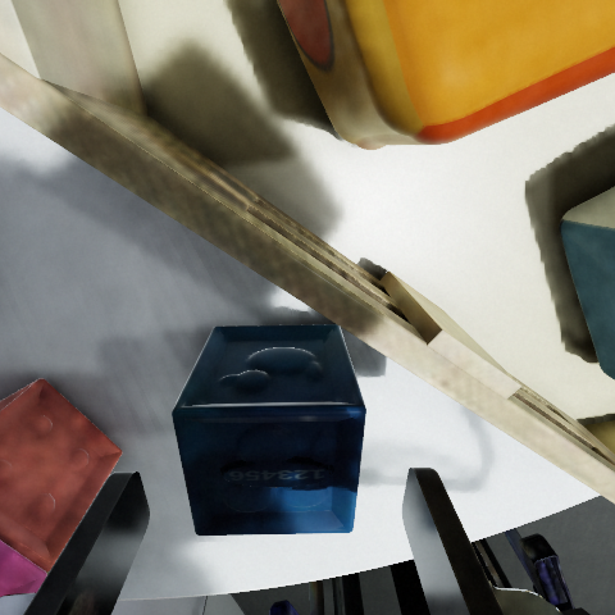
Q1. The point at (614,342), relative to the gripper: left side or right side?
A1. Right.

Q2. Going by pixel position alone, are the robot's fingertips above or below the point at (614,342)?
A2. Below.

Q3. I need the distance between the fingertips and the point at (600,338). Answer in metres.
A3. 0.131 m.

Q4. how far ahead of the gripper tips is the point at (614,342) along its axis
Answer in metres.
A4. 0.030 m.

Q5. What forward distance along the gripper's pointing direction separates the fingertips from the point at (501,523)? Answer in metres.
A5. 0.051 m.

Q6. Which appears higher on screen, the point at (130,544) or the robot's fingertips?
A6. The robot's fingertips.

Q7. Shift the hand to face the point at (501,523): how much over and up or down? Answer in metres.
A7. 0.127 m right and 0.109 m down.

